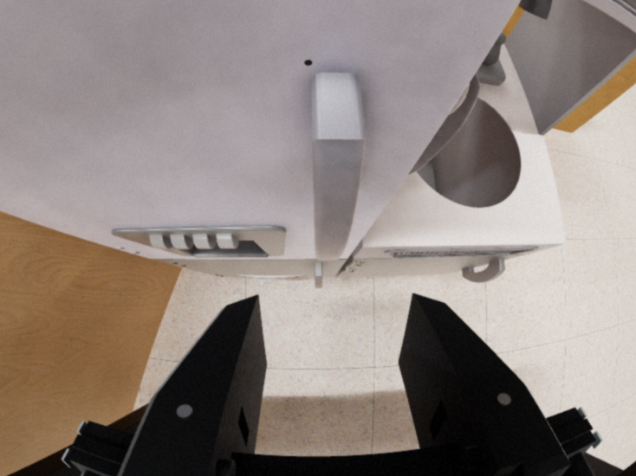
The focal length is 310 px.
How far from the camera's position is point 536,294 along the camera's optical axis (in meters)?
0.713

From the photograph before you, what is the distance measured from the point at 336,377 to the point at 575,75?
0.721m

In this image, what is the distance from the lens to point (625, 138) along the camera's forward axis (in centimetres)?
83.5

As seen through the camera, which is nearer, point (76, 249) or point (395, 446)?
point (76, 249)

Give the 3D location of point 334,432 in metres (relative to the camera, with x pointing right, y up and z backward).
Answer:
(0.040, -0.472, -0.649)

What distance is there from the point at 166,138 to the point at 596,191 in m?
1.258

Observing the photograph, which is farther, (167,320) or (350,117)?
(167,320)

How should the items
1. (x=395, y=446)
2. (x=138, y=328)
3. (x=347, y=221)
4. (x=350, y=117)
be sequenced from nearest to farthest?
1. (x=350, y=117)
2. (x=347, y=221)
3. (x=138, y=328)
4. (x=395, y=446)

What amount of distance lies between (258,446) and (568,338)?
932 mm

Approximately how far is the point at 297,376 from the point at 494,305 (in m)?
0.533

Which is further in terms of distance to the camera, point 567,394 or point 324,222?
point 567,394

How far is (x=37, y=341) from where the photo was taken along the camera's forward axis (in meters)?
0.297

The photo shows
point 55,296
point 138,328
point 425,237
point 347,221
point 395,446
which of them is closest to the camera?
point 347,221

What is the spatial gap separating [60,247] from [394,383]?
72.6 centimetres

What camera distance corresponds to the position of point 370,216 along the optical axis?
177 millimetres

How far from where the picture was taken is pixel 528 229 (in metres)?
0.283

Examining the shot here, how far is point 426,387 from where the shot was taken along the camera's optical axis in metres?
0.060

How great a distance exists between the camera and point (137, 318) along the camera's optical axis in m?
0.576

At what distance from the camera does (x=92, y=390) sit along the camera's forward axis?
17.76 inches

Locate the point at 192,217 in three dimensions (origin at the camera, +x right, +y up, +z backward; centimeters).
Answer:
(-7.4, 1.2, -17.3)

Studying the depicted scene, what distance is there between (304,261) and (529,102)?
1.211 feet

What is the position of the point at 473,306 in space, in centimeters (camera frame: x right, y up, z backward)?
(39.8, -17.5, -70.9)

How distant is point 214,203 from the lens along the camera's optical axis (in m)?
0.149
